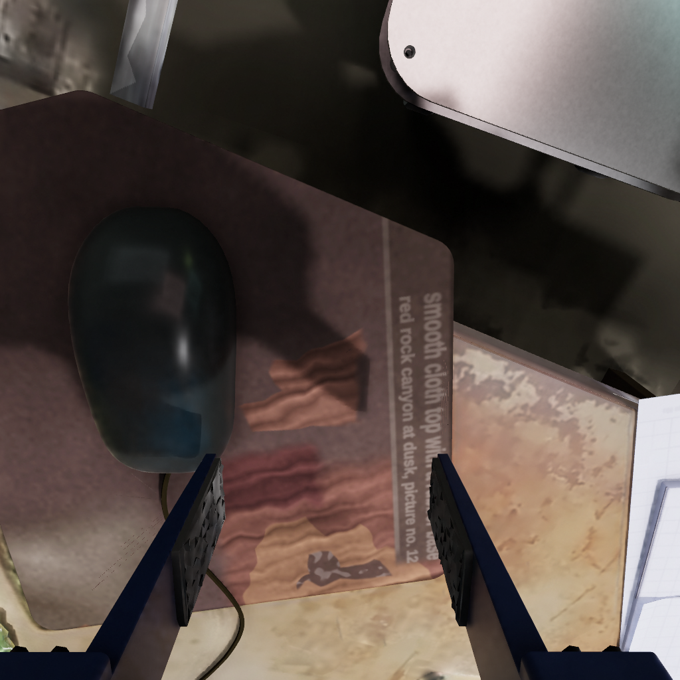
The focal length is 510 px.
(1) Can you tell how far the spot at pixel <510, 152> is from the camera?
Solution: 36.2 inches.
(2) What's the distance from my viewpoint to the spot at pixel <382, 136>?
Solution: 35.5 inches.
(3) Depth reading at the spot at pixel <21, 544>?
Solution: 9.8 inches.
